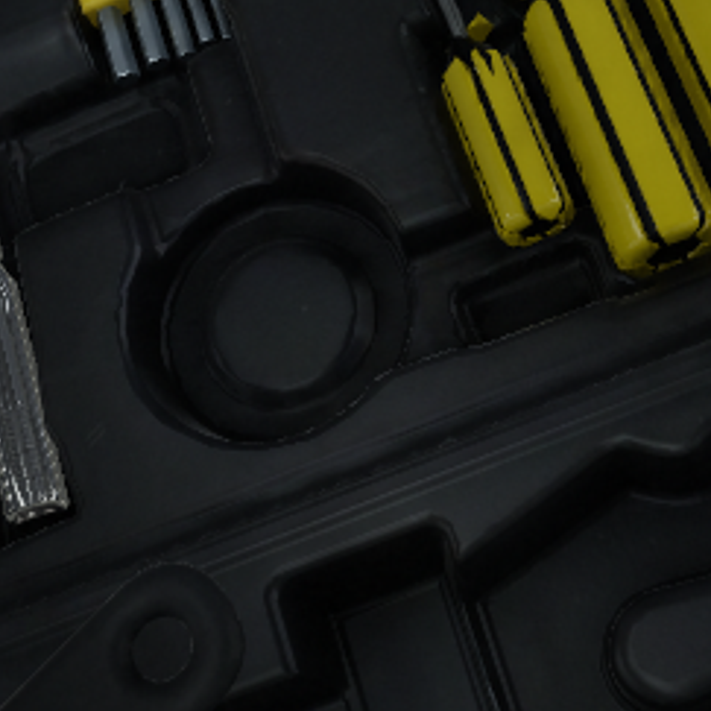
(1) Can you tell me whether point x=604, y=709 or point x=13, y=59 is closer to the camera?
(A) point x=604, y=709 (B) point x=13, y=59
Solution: (A)
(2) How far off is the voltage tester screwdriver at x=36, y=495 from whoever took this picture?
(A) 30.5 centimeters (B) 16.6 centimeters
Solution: (A)
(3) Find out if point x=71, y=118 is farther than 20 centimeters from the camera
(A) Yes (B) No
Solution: (A)
